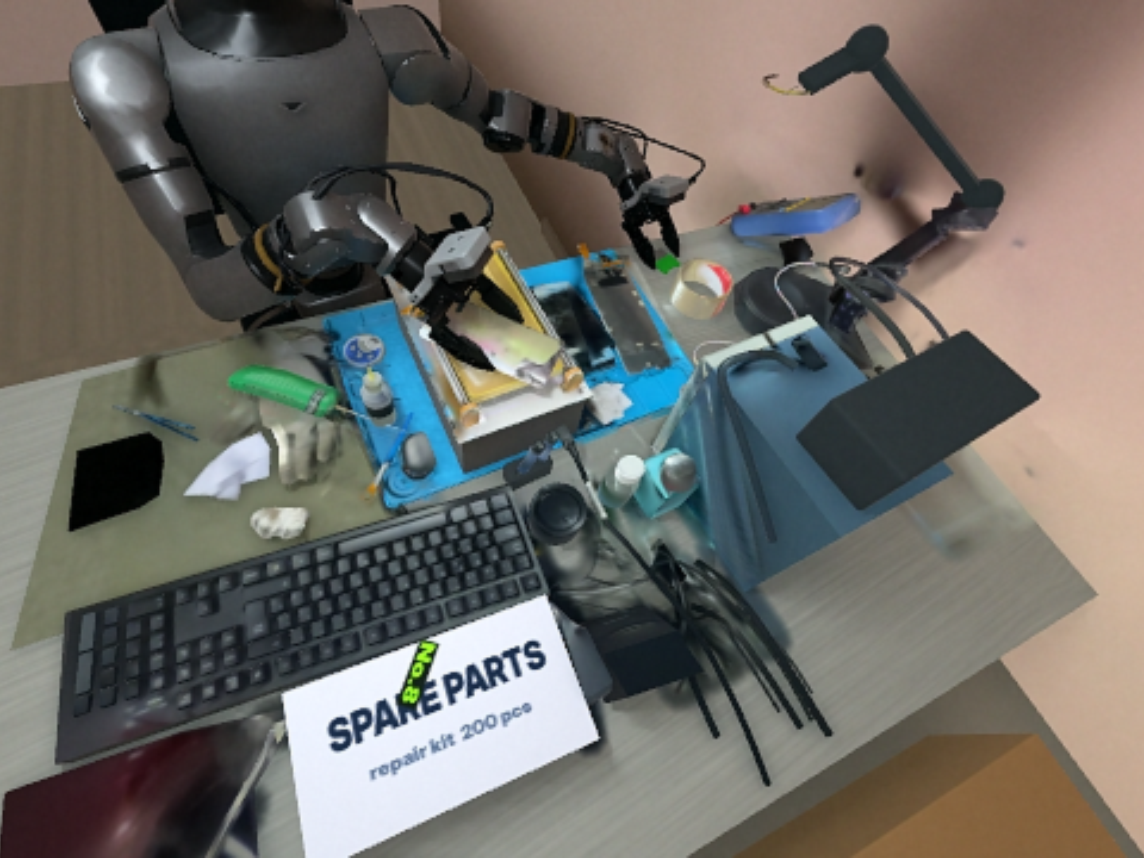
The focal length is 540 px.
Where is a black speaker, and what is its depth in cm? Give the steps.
Position in the image: (632, 635)
Opposite edges: (603, 660), (681, 635)
Span in pixels = sqrt((681 - 603)^2 + (660 - 635)^2) = 82 px
Actual span ≈ 7.8 cm
Depth = focal length * actual span / span in pixels = 540 * 7.8 / 82 = 51.4 cm
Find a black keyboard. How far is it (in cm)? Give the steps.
Position in the image: (356, 592)
Opposite edges: (261, 555), (303, 681)
Span in pixels = sqrt((303 - 261)^2 + (681 - 555)^2) = 133 px
Actual span ≈ 13.9 cm
Depth = focal length * actual span / span in pixels = 540 * 13.9 / 133 = 56.4 cm
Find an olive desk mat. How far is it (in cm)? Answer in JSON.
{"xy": [210, 530], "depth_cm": 59.2}
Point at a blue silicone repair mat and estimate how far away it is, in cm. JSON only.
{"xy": [399, 489], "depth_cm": 63.9}
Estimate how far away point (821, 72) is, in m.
0.591
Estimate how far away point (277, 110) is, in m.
0.531
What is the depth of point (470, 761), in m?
0.448
